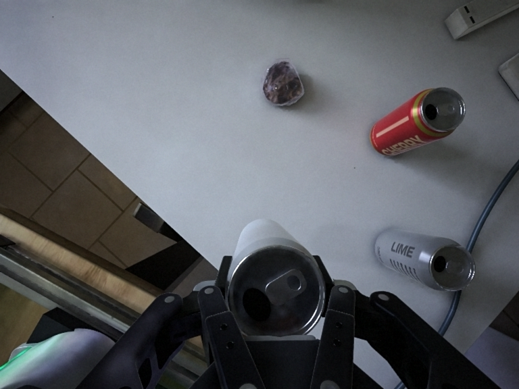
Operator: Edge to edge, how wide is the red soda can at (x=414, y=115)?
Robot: 63mm
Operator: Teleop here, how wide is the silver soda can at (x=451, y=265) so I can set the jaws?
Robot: 64mm
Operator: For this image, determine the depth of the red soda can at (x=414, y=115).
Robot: 286mm
